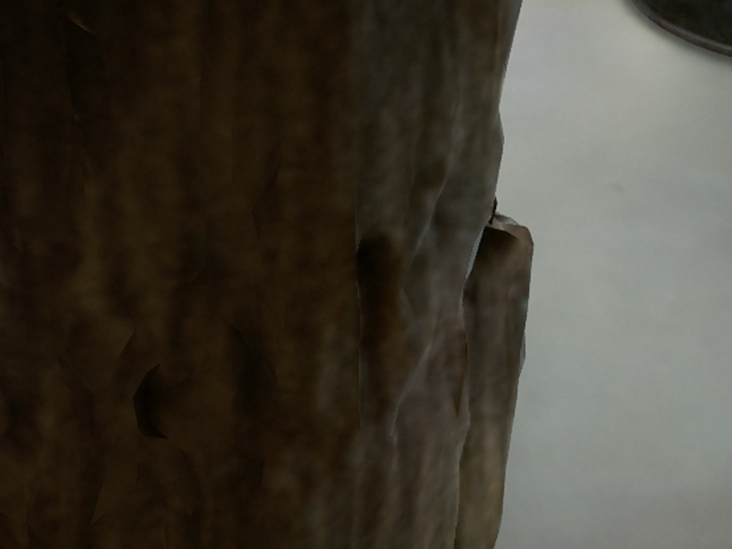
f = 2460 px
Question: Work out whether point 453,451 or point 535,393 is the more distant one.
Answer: point 535,393

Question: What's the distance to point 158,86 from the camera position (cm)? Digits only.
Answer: 29.8

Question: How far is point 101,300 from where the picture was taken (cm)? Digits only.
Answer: 31.1

